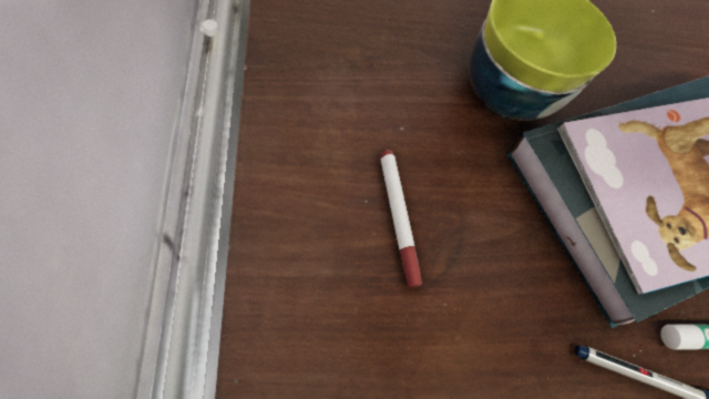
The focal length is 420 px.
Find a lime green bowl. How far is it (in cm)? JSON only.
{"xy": [552, 37], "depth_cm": 41.5}
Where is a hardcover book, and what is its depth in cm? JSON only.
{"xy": [568, 206], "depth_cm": 35.1}
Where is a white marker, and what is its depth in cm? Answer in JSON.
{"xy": [626, 369], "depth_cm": 32.5}
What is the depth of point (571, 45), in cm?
40.7
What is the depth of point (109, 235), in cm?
28.3
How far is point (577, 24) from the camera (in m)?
0.40
